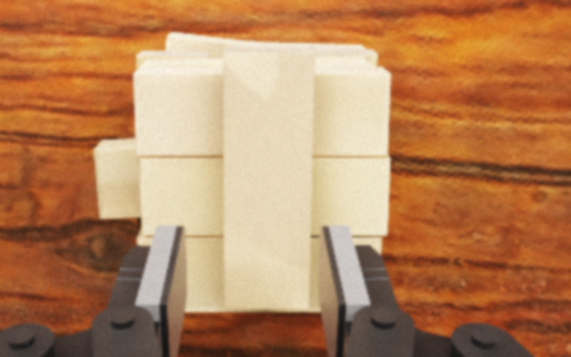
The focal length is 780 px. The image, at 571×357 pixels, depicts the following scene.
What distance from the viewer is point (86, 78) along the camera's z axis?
32.6cm

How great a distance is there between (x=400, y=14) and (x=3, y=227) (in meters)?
0.195

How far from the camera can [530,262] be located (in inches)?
14.00

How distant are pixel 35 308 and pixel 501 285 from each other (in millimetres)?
211

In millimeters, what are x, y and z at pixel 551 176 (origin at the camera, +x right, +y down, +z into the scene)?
(115, -1, 344)

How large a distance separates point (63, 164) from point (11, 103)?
0.111ft

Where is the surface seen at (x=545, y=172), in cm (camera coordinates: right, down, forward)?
(11.2, -0.3, 34.4)

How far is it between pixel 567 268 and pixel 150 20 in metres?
0.213

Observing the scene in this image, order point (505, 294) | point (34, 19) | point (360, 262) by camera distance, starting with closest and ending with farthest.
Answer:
point (360, 262) < point (34, 19) < point (505, 294)

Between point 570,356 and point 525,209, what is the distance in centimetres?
7.5

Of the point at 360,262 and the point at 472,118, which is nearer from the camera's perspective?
the point at 360,262

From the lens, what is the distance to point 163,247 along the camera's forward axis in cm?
18.2

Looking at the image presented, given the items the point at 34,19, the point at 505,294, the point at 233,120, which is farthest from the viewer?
the point at 505,294

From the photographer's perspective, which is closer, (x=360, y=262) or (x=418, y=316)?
(x=360, y=262)

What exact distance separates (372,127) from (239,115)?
0.042 meters

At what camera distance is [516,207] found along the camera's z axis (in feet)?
1.143

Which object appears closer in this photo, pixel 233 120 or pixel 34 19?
pixel 233 120

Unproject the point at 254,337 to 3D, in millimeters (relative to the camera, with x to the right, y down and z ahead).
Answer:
(-14, 73, 362)

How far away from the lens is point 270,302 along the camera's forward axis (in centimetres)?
22.7

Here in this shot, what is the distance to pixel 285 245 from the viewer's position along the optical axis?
0.730ft

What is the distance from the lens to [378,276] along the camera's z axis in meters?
0.180

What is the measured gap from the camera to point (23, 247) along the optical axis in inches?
13.61

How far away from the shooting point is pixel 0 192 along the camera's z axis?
33.8 centimetres
